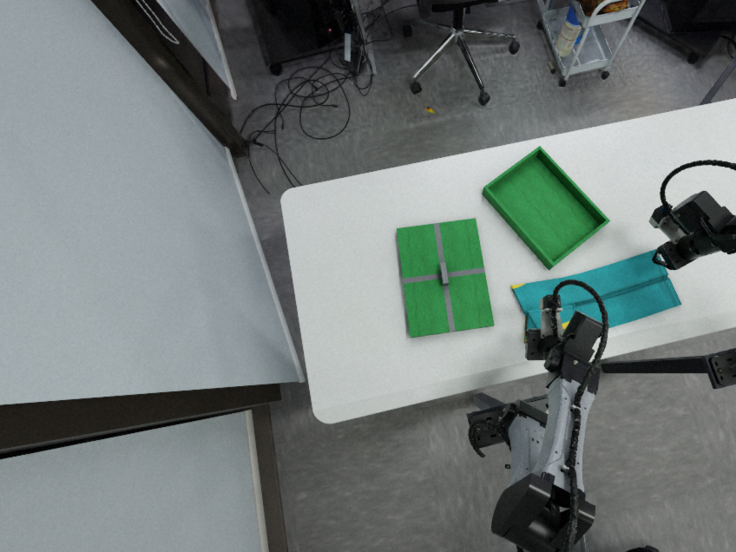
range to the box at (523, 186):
37.5 inches.
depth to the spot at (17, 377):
27.0 inches.
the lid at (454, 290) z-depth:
35.5 inches.
